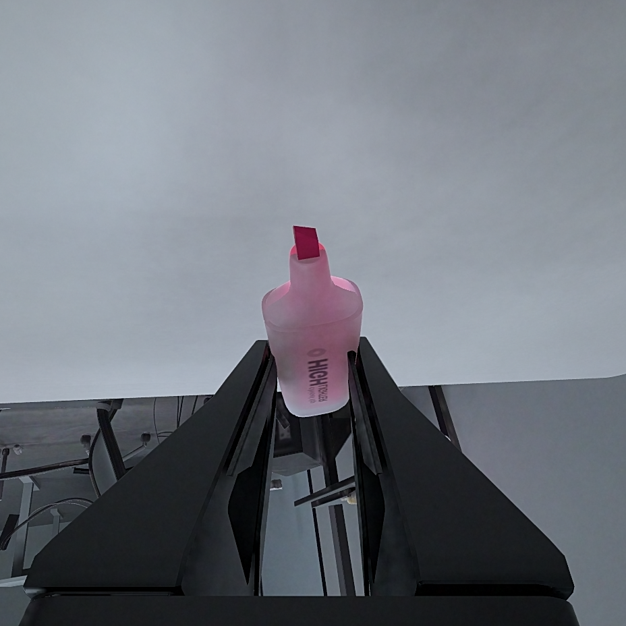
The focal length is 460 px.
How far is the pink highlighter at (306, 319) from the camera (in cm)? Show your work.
True size ≈ 2.3 cm
Opposite edges: (265, 329), (362, 307)
Size in the image = √((362 - 265)² + (329 - 307)²) = 99 px
Distance = focal length · true size / size in the image = 460 · 2.3 / 99 = 10.7 cm
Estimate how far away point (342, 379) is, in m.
0.140
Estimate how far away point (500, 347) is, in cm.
46.0
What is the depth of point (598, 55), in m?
0.177
